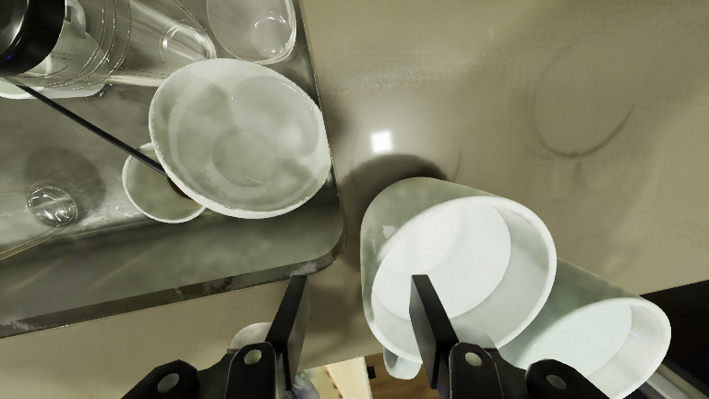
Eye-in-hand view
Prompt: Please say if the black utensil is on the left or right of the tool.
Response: left

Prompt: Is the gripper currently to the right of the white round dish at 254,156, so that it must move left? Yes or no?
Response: yes

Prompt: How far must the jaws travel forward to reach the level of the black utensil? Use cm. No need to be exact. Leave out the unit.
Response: 15

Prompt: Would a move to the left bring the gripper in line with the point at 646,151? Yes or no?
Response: no

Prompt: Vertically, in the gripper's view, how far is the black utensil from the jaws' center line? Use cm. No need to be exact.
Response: 8 up

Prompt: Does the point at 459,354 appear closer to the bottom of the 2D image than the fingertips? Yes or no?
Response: yes

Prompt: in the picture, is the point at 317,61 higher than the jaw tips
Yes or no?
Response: yes

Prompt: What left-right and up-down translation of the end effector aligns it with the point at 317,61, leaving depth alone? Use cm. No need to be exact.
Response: 2 left, then 11 up

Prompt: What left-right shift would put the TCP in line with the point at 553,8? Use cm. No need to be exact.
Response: 11 right

